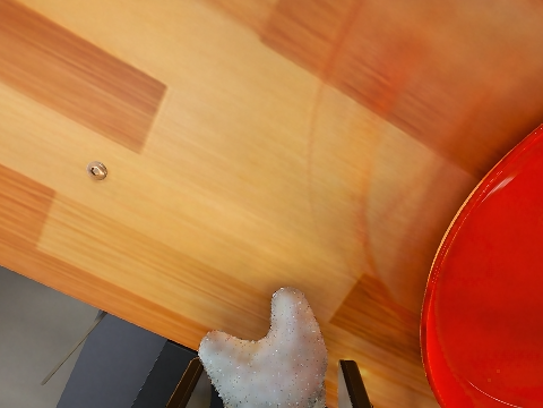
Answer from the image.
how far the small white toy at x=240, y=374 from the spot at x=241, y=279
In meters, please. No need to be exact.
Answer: 0.04 m
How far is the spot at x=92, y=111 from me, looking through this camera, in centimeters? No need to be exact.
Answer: 10 cm
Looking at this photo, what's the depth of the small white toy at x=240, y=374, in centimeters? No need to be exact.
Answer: 8 cm
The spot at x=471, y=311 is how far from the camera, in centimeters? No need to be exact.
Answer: 11 cm
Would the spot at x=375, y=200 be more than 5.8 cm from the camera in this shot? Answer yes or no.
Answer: Yes
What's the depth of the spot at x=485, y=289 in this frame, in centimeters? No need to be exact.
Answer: 11 cm
